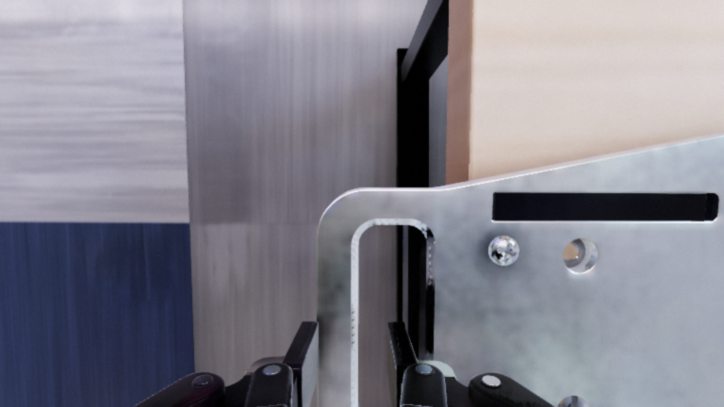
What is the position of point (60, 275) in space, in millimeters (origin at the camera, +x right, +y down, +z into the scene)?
(-789, 189, 896)

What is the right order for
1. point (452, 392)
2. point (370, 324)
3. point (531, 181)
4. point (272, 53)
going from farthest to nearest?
point (370, 324), point (272, 53), point (531, 181), point (452, 392)

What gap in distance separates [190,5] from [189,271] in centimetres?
67.8

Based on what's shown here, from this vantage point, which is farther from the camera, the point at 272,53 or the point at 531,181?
the point at 272,53

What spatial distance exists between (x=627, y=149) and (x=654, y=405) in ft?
0.378

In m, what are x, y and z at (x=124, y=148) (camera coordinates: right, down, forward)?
(-0.607, -0.141, 0.876)

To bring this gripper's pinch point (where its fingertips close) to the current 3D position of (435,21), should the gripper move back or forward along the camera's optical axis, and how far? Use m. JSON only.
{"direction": "forward", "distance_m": 0.352}

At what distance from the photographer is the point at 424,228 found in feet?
0.472

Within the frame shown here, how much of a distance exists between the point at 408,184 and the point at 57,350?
1.028 meters

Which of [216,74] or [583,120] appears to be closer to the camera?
[583,120]

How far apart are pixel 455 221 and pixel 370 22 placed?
86.1cm

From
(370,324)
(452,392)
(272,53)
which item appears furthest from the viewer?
(370,324)

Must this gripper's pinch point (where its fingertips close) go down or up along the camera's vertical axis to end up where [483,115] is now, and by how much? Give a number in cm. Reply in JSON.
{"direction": "up", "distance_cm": 10.2}

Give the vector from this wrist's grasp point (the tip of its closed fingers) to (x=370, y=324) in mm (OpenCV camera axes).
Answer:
(28, 266, 777)

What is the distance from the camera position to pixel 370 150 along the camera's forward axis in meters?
0.890

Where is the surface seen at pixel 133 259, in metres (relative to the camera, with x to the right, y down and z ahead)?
(-0.599, 0.147, 0.897)

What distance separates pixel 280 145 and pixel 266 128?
0.183ft

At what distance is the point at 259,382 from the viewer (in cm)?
9.6

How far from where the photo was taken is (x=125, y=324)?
909mm

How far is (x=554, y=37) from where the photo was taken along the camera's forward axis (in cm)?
15.8

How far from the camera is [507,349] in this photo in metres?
0.147

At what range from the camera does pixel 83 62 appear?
2.816 feet

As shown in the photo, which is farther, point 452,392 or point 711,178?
point 711,178

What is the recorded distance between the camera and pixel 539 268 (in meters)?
0.145

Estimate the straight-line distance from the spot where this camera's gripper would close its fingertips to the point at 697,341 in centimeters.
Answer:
14.9

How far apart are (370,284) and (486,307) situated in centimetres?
79.0

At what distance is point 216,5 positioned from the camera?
0.856 meters
